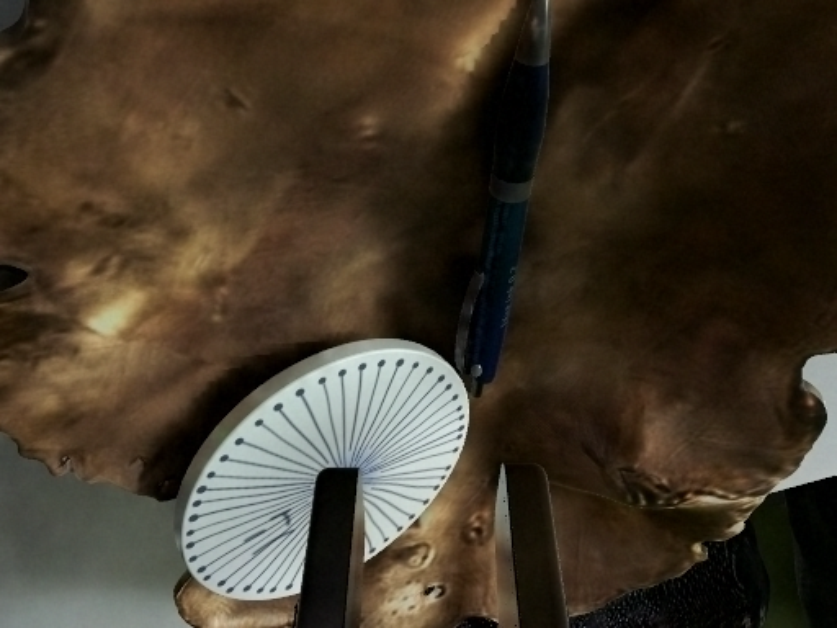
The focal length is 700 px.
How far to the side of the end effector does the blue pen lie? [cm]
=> 2.2cm right
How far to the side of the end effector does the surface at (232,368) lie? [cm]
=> 5.5cm left
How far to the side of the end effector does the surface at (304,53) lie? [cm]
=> 2.2cm left
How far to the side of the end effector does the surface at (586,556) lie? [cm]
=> 7.1cm right
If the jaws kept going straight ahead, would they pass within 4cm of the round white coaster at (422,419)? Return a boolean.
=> false
